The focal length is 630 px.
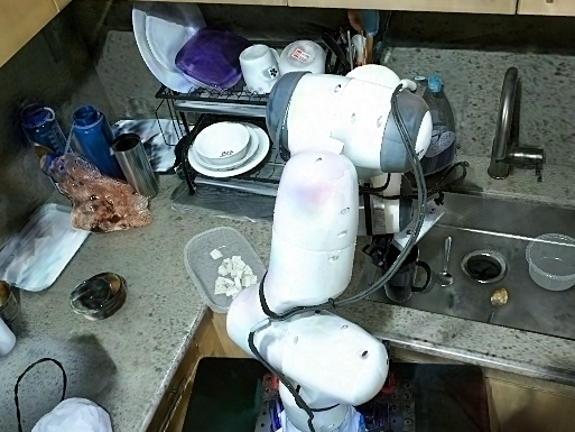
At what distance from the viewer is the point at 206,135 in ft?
5.521

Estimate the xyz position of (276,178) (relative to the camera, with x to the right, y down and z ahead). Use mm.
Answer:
(-30, -98, 1661)

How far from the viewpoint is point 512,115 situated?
153.8cm

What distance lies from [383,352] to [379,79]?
14.69 inches

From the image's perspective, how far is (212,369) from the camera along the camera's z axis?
134.3cm

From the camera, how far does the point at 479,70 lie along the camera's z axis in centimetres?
147.8

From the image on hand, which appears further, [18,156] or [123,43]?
[123,43]

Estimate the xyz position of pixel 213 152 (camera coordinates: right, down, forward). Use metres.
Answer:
(-0.201, -0.174, 1.695)

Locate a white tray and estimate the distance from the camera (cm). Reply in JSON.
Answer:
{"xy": [40, 245], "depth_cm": 166.1}

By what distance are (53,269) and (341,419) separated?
0.920m

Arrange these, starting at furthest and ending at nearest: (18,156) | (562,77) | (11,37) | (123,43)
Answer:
(123,43) → (18,156) → (562,77) → (11,37)

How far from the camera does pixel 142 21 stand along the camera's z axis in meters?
1.406

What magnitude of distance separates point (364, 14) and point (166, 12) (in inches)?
19.18

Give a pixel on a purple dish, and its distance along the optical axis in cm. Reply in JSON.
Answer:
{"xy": [212, 70], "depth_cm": 147.2}

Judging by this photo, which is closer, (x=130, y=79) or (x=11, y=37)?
(x=11, y=37)

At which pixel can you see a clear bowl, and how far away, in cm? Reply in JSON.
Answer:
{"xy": [550, 272], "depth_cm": 156.5}

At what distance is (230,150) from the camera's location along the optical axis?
1697mm

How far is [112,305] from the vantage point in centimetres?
144.7

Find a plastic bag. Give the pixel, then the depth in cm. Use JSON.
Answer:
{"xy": [105, 202], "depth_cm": 165.5}

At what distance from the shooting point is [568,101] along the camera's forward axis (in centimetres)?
146.3

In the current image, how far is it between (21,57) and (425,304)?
121.3cm
